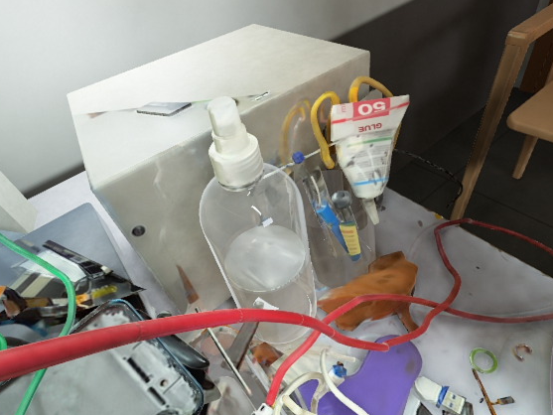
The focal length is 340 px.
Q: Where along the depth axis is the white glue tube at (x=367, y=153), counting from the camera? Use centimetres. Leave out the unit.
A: 24.8
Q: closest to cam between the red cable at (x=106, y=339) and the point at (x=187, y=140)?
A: red cable at (x=106, y=339)
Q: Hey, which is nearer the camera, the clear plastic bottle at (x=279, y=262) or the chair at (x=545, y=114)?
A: clear plastic bottle
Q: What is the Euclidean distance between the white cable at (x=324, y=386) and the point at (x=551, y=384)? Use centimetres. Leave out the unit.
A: 15.7
